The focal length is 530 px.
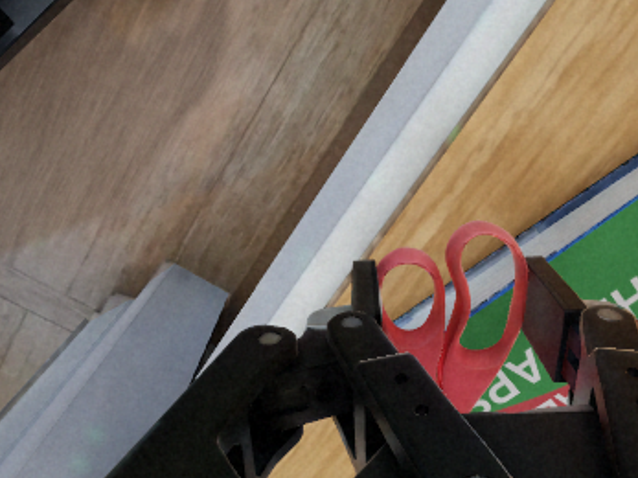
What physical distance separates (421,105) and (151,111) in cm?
81.3

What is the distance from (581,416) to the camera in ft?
0.294

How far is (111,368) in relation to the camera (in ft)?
2.350

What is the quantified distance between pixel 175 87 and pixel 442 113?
2.608ft

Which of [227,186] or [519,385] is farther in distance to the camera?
[227,186]

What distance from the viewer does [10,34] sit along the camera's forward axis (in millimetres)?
769

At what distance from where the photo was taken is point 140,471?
81mm

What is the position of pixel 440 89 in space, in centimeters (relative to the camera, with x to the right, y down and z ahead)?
(4.9, -6.0, 21.4)

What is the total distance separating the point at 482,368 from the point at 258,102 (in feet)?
2.721

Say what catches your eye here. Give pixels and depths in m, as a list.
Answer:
- red scissors (458, 374): 0.165 m

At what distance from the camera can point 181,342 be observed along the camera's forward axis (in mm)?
844

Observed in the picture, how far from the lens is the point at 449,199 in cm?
22.3

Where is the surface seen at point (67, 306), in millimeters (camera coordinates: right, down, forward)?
(-496, 135, 1081)

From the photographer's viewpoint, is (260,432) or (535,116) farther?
(535,116)

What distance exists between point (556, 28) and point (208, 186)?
838 mm

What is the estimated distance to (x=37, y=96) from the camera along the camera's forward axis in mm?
944

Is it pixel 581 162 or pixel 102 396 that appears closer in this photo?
pixel 581 162

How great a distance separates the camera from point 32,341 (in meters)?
1.111
